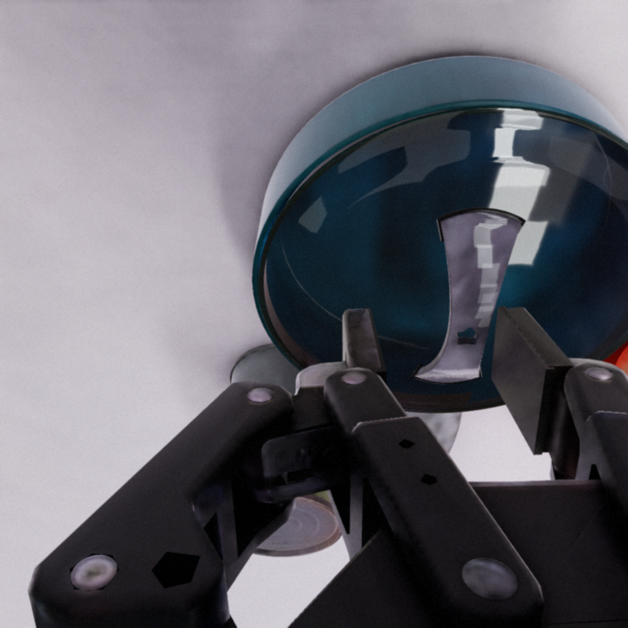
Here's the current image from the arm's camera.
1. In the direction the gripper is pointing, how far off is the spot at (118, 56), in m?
0.02
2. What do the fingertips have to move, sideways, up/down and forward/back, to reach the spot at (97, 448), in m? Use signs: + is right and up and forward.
(-0.13, -0.09, 0.09)
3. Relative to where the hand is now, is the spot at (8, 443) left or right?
left
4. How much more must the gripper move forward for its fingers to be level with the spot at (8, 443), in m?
0.09
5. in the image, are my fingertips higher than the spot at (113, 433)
yes
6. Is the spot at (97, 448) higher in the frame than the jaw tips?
no
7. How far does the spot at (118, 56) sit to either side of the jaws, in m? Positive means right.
-0.08
